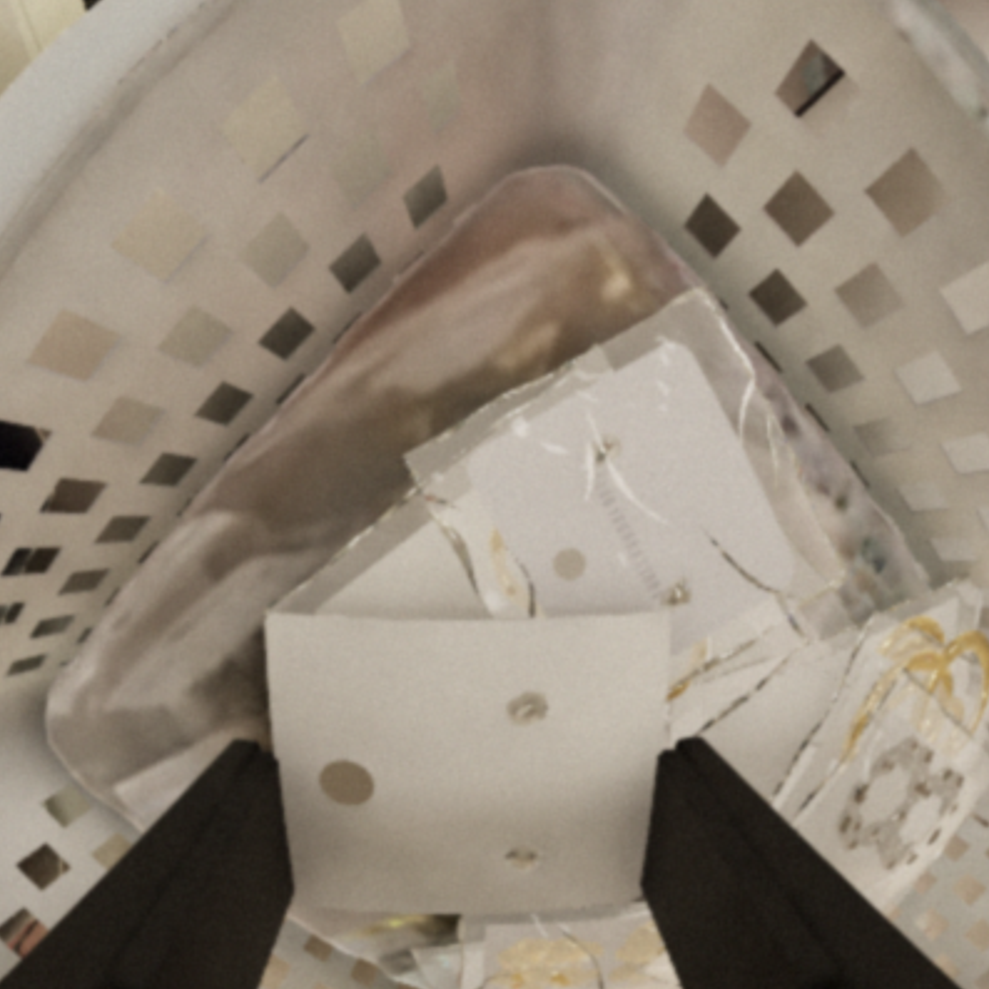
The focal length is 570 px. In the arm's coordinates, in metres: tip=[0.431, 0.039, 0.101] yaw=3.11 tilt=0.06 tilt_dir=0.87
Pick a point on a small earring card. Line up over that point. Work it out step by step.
Small earring card: at (668, 474)
Spot straight below the gripper: (470, 777)
Error right in the picture: about 0.026 m
Error up in the picture: about 0.046 m
Picture right, in the arm's axes = (cos(yaw), sin(yaw)) = (cos(3.11), sin(3.11)) = (-1.000, 0.032)
Picture up, in the arm's axes = (-sin(yaw), cos(yaw)) = (-0.032, -1.000)
Move = error right * picture right + error up * picture up = 0.026 * (-1.000, 0.032) + 0.046 * (-0.032, -1.000) = (-0.027, -0.045) m
New position = tip + move = (0.431, 0.039) + (-0.027, -0.045) = (0.404, -0.006) m
Length of the move = sqrt((-0.027)^2 + (-0.045)^2) = 0.052 m
Lined up to begin with (within 0.02 m)? 0.052 >= 0.02, so no
